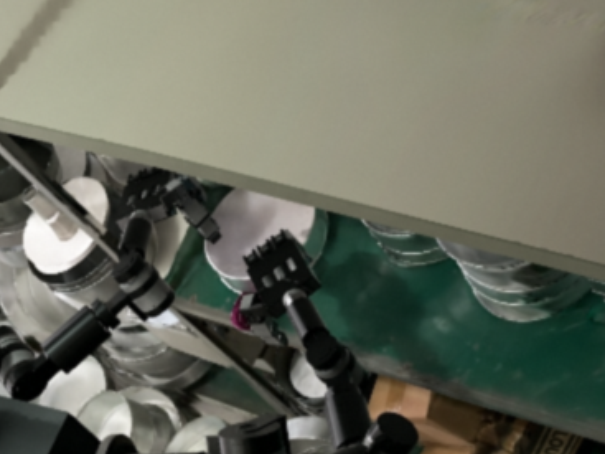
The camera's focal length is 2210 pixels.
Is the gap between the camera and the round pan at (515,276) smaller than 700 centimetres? yes
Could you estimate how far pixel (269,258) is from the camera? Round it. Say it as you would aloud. three hundred ninety-five centimetres
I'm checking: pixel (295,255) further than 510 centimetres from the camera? no
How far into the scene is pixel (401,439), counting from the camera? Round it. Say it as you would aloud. three hundred forty-eight centimetres
